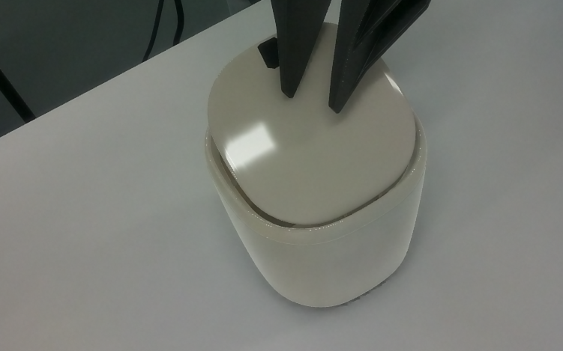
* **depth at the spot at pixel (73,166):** 0.54 meters
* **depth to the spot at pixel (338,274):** 0.36 meters
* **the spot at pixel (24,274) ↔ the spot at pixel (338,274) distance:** 0.30 meters
